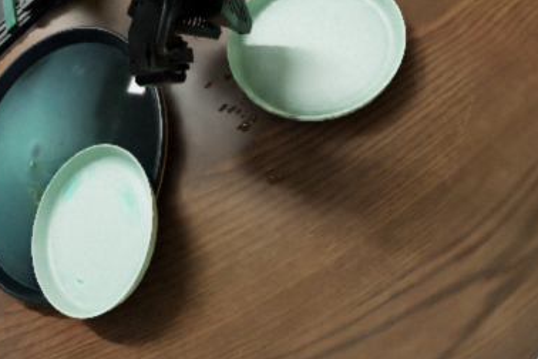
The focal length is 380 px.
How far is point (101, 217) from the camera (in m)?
0.363
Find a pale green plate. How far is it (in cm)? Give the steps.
Pixel: (339, 63)
Edges: (228, 42), (405, 42)
Size in the image = 405 - 228 = 177 px
True size ≈ 18.6 cm
Depth = focal length × true size / size in the image = 380 × 18.6 / 177 = 39.9 cm
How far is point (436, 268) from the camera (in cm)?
31.0
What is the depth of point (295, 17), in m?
0.406
